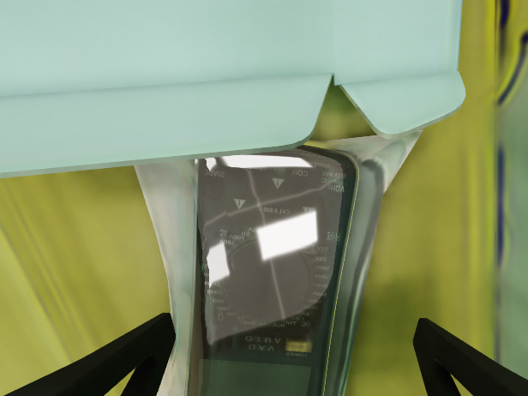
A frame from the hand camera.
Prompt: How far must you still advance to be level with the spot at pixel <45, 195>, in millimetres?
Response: approximately 59 mm

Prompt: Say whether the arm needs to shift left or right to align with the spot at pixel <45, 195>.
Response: left

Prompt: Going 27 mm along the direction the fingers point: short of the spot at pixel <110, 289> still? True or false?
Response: true

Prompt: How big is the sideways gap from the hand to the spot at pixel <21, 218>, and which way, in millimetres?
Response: left by 157 mm

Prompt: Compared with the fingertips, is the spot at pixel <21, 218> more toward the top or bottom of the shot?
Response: top

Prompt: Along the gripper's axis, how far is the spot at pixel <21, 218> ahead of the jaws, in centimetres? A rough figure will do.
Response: approximately 6 cm

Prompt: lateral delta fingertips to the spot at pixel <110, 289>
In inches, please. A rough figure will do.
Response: left by 5 in

